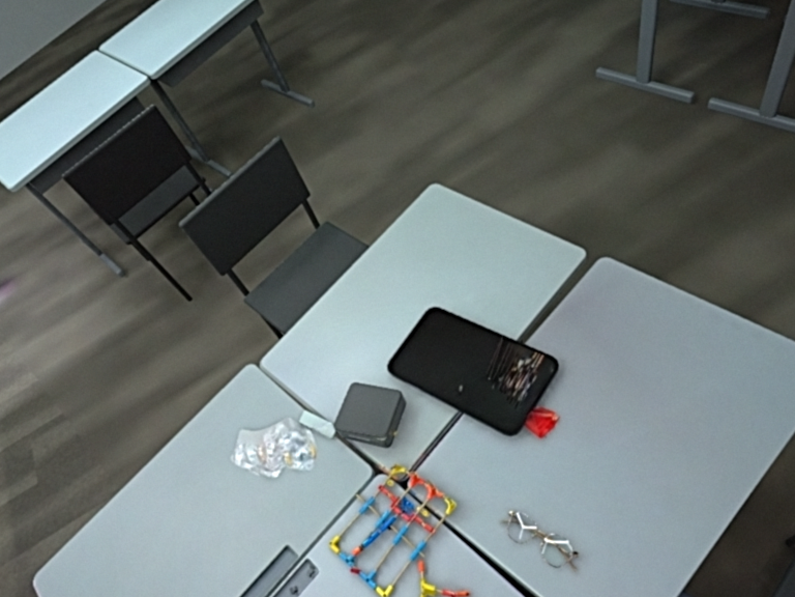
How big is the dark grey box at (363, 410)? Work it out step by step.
Actual size ≈ 13.1 cm
Edge pixels: (342, 403), (399, 424)
Apparent size = sqrt((399 - 342)^2 + (424 - 403)^2) = 61 px
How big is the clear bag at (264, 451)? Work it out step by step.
Actual size ≈ 20.5 cm
Edge pixels: (229, 459), (314, 440)
Apparent size = sqrt((314 - 229)^2 + (459 - 440)^2) = 87 px
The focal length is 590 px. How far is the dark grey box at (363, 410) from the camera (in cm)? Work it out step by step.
Distance from the camera = focal length * actual size / apparent size = 590 * 13.1 / 61 = 126.7 cm
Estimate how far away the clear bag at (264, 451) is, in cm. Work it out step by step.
Distance from the camera = focal length * actual size / apparent size = 590 * 20.5 / 87 = 139.0 cm
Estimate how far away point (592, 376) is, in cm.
120.6
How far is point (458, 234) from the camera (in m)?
1.50
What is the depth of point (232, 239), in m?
1.80
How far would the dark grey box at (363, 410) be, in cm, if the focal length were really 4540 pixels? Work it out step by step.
Distance from the camera = focal length * actual size / apparent size = 4540 * 13.1 / 61 = 975.0 cm
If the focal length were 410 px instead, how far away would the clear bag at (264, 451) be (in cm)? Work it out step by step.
Distance from the camera = focal length * actual size / apparent size = 410 * 20.5 / 87 = 96.6 cm
